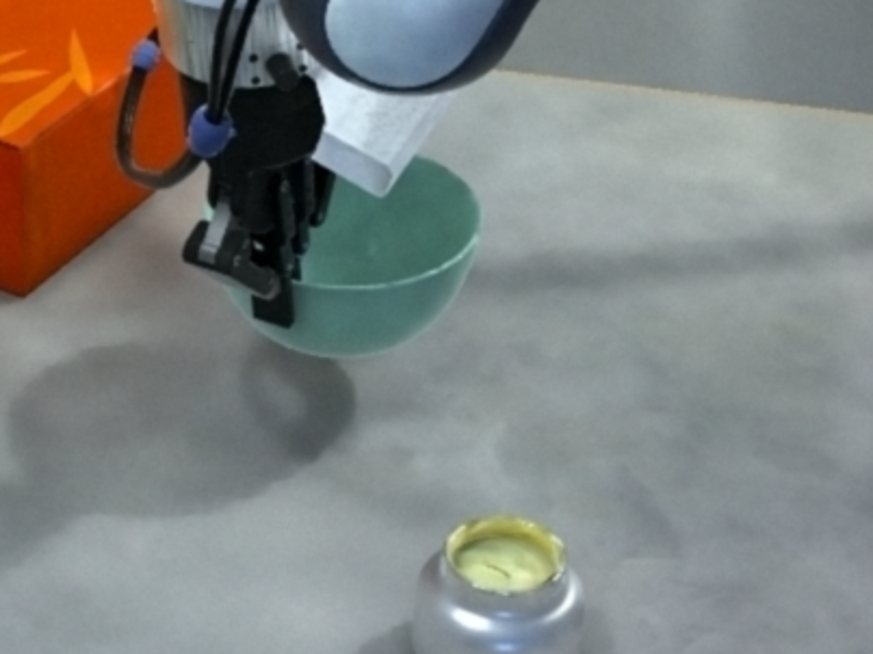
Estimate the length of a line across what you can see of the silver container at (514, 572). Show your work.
Physical size ~ 7.9 cm
Edges: (416, 601), (582, 617)
Size in pixels = sqrt((582 - 416)**2 + (617 - 601)**2) = 167 px
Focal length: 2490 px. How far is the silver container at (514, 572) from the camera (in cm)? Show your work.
Depth = focal length * physical size / size in pixels = 2490 * 7.9 / 167 = 117.8 cm
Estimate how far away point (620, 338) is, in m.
1.443
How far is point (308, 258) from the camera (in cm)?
141.5
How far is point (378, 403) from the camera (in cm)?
138.0
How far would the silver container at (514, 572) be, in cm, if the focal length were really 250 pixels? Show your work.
Depth = focal length * physical size / size in pixels = 250 * 7.9 / 167 = 11.8 cm
